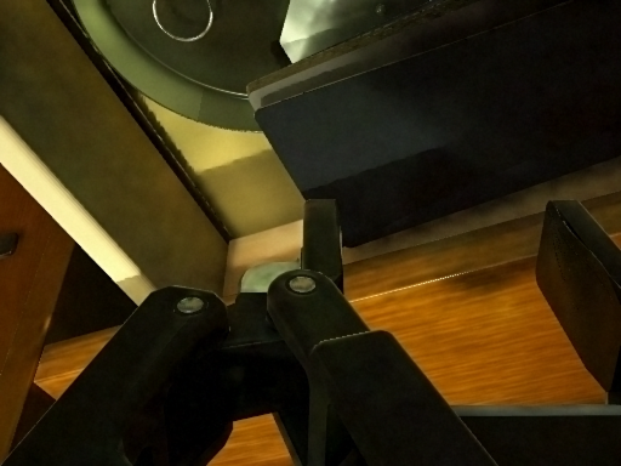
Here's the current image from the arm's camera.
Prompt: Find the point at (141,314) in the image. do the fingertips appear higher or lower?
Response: Higher.

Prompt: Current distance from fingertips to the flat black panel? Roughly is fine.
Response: 5 in.

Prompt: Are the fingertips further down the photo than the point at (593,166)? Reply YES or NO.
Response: YES.

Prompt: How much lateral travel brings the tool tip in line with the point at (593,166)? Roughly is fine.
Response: Right by 4 in.

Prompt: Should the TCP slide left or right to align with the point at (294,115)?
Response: Left.

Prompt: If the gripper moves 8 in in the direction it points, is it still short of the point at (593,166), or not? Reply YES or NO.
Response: NO.

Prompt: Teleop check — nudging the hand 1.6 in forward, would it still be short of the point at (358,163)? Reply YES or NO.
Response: YES.

